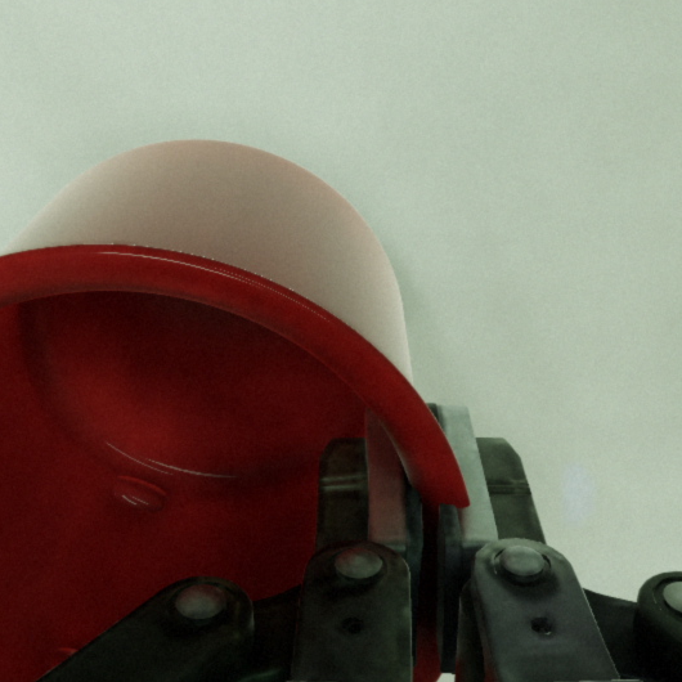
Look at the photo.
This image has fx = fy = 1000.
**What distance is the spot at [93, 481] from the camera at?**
207mm

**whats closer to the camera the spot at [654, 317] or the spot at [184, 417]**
the spot at [184, 417]

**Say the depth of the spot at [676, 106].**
235mm

